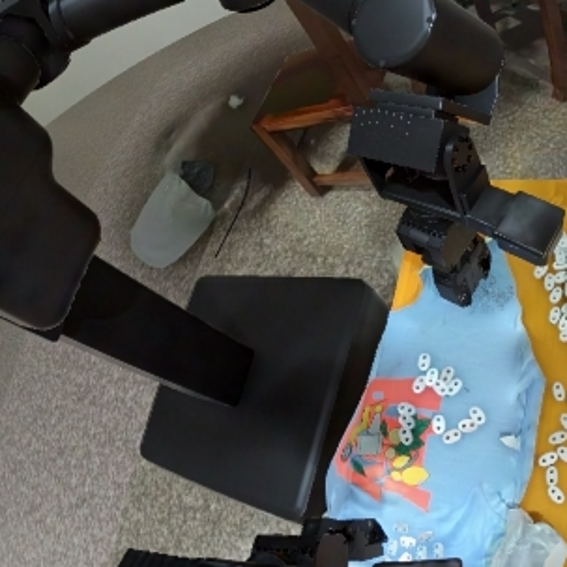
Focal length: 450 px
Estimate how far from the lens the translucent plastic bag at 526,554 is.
~12.8 in
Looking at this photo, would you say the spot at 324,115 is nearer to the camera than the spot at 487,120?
no
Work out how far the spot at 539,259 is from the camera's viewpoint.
~11.8 in
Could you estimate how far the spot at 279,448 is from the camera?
~35.7 in
